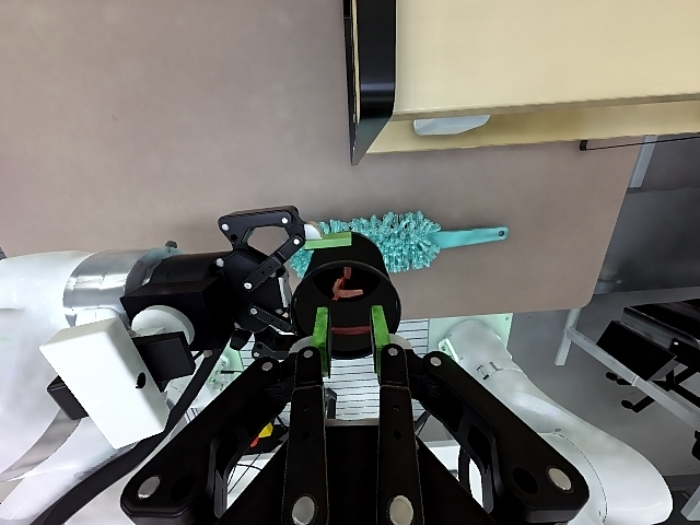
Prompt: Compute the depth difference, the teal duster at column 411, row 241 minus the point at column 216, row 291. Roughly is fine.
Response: Something like 21 centimeters.

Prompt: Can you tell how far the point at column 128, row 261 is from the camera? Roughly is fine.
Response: Maybe 19 centimeters.

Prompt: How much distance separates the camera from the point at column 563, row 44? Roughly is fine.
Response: The camera is 8 centimeters from the point at column 563, row 44.

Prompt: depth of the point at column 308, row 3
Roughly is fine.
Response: I'd say 34 centimeters.

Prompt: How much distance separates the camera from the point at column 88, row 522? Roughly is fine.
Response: Approximately 36 centimeters.

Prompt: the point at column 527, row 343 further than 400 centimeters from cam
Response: No

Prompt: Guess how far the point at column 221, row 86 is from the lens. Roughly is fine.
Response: Around 37 centimeters.

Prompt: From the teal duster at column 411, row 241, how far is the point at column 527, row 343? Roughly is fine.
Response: Looks like 177 centimeters.

